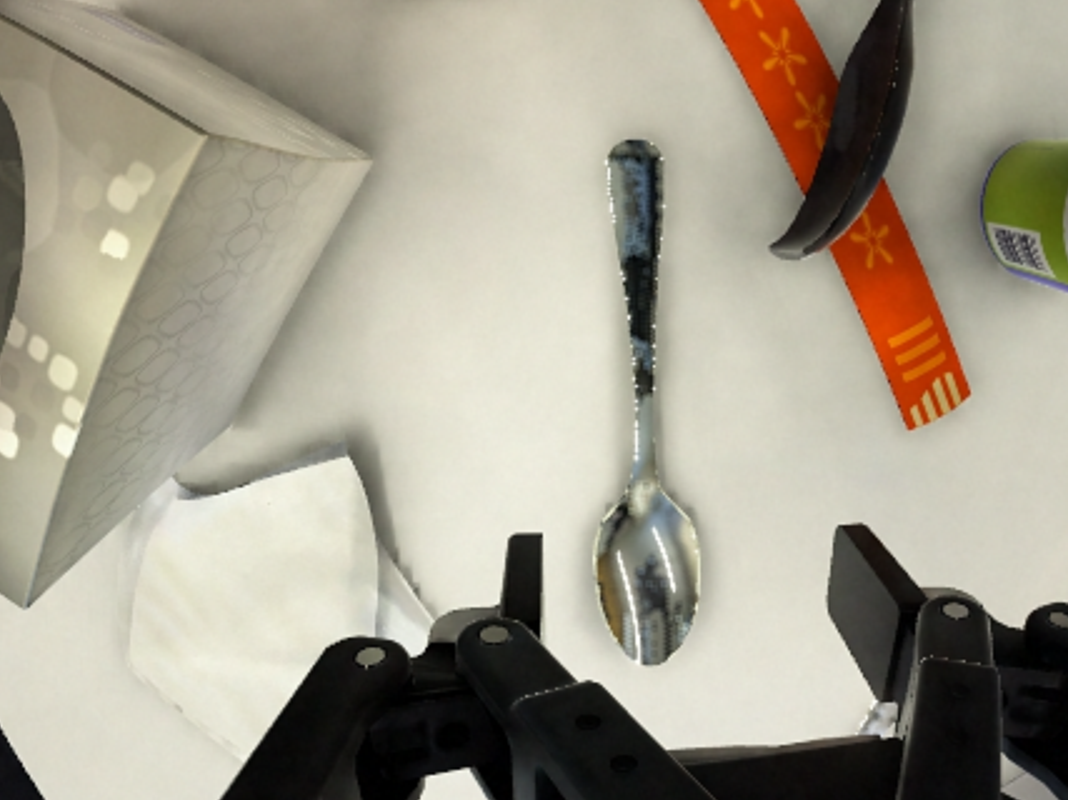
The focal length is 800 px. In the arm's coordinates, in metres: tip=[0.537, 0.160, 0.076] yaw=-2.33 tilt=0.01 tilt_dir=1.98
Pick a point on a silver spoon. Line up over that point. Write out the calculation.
Silver spoon: at (654, 586)
Where the gripper would land: (642, 422)
Offset right in the image ≈ 0.006 m
Offset up in the image ≈ -0.063 m
Image right, in the arm's axes = (cos(yaw), sin(yaw)) = (cos(-2.33), sin(-2.33)) = (-0.688, -0.725)
Image up, in the arm's axes = (-sin(yaw), cos(yaw)) = (0.725, -0.688)
Move = offset right × image right + offset up × image up = 0.006 × (-0.688, -0.725) + (-0.063) × (0.725, -0.688) = (-0.050, 0.039) m
Target = tip + move = (0.537, 0.160) + (-0.050, 0.039) = (0.487, 0.199) m
Distance to move = √((-0.050)² + 0.039²) = 0.063 m
Lined up to begin with (within 0.02 m)? 0.063 ≥ 0.02, so no
